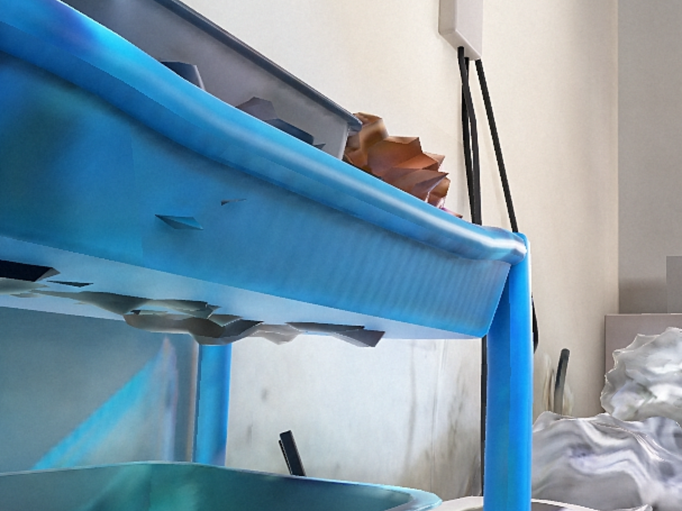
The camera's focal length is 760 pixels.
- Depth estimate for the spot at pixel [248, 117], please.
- 17.3 centimeters
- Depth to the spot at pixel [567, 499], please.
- 68.7 centimeters
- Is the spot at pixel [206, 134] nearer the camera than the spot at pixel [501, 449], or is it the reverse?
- the spot at pixel [206, 134]
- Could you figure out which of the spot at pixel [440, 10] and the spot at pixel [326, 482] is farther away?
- the spot at pixel [440, 10]
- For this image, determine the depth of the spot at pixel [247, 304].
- 22.9 centimeters
